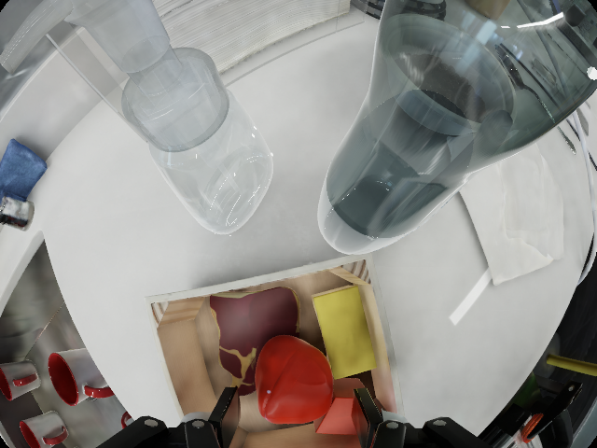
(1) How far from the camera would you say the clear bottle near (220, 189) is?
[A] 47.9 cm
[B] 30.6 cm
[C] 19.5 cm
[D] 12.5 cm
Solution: D
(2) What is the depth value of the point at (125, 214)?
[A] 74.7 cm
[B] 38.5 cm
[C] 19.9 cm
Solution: C
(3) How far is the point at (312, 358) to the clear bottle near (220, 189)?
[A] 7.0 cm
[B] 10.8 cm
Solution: B
